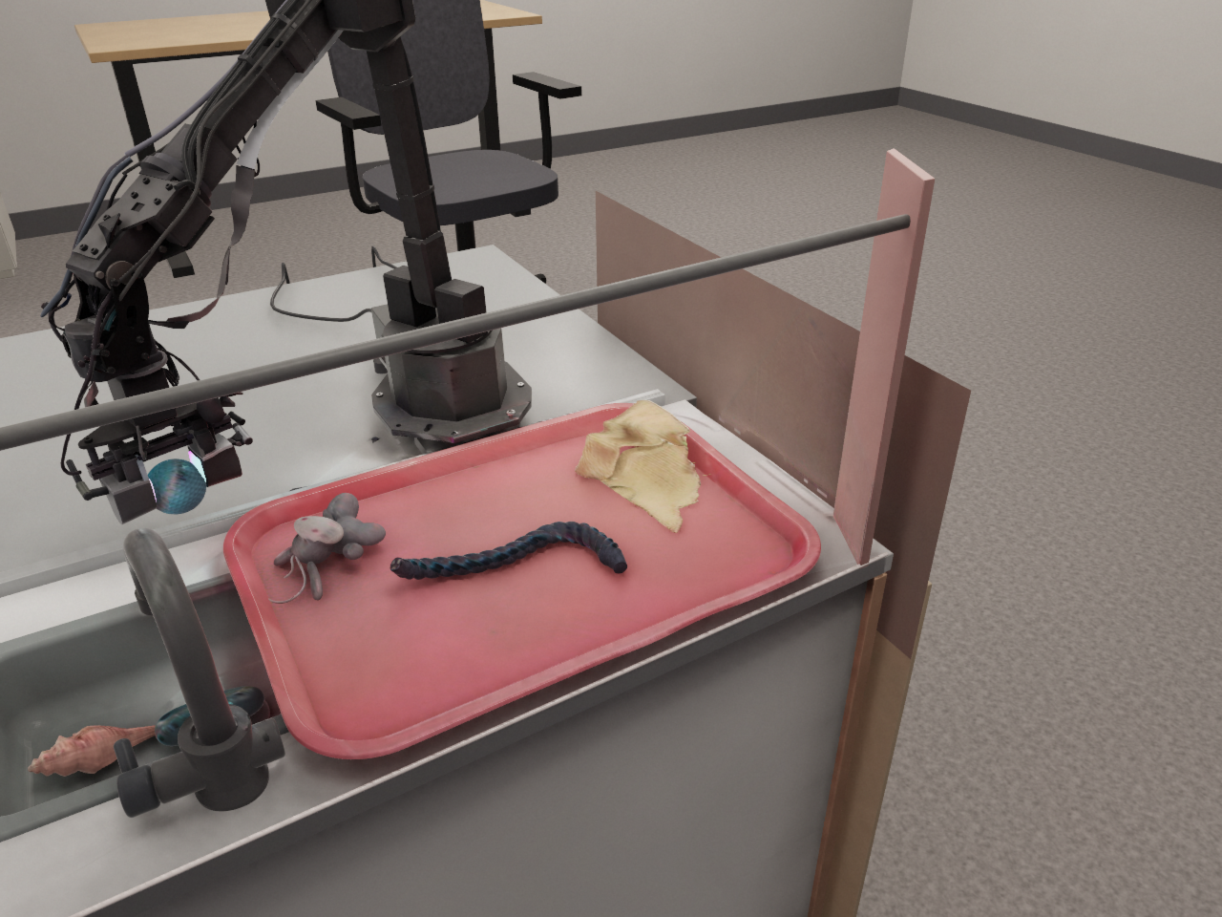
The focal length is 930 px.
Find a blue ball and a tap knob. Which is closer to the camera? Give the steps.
Blue ball: at (173, 491), depth ≈ 67.5 cm
Tap knob: at (132, 783), depth ≈ 52.1 cm
Compare the depths: 52.1 < 67.5
Closer to the camera: tap knob
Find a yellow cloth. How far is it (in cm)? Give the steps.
Position in the image: (655, 479)
Endpoints: (603, 430), (698, 488)
Apparent size = sqrt((698 - 603)^2 + (488 - 430)^2) = 111 px
Physical size ≈ 9.7 cm
Depth = focal length * physical size / apparent size = 930 * 9.7 / 111 = 81.3 cm
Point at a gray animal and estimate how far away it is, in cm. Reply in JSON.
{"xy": [307, 550], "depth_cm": 69.6}
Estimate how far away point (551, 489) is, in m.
0.808
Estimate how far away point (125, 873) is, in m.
0.510
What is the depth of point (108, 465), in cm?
64.7
